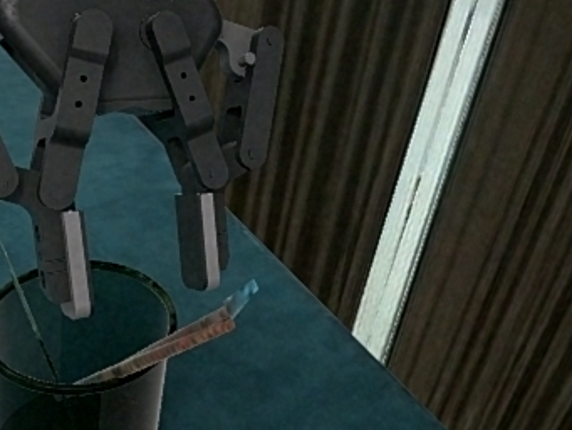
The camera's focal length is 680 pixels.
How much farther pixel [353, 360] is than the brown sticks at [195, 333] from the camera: 244 millimeters.
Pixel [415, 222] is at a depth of 889 millimeters.
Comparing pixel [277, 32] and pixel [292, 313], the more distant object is pixel [292, 313].
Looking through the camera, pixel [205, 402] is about 423 millimeters away.
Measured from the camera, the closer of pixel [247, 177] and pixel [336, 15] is pixel [336, 15].
